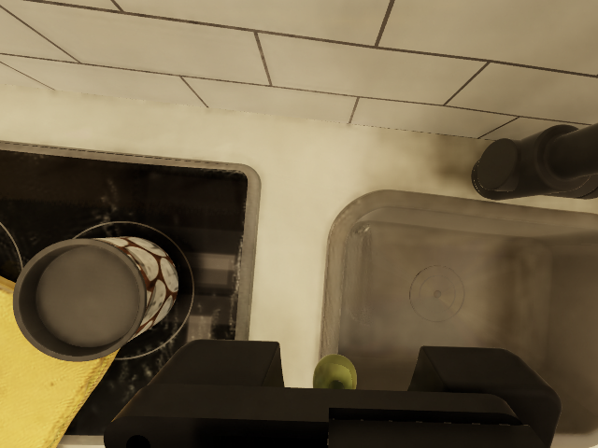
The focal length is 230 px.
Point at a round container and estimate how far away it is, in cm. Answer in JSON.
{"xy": [135, 284], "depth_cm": 12.9}
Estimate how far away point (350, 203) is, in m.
0.166
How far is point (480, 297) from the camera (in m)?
0.246
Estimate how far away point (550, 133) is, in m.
0.124
